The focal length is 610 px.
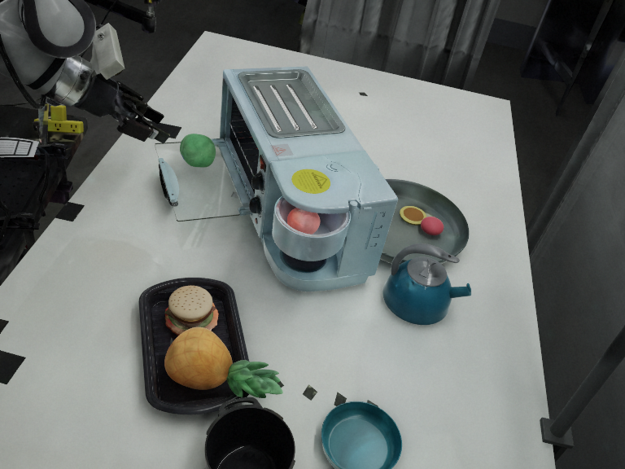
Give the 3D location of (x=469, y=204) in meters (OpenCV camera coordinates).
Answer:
(0.350, -0.066, 1.351)

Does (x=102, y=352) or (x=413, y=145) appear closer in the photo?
(x=102, y=352)

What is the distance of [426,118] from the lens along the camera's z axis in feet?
5.261

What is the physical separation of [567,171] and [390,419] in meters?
1.327

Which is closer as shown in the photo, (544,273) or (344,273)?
(344,273)

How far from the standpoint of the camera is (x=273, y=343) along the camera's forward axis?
99.1 cm

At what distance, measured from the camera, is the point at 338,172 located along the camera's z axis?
1012 mm

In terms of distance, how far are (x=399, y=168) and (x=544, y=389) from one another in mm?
608

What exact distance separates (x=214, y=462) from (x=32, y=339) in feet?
1.141

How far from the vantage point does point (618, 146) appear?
63.50 inches

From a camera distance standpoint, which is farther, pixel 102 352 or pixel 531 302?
pixel 531 302

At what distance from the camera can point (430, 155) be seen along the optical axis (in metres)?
1.473

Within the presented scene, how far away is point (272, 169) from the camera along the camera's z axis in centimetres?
100.1

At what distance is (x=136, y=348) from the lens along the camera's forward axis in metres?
0.943

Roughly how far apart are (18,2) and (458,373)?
0.922 m

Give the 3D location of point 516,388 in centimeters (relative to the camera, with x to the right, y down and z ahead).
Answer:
(33.4, 25.3, 99.7)

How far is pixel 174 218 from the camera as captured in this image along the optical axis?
117.3 centimetres

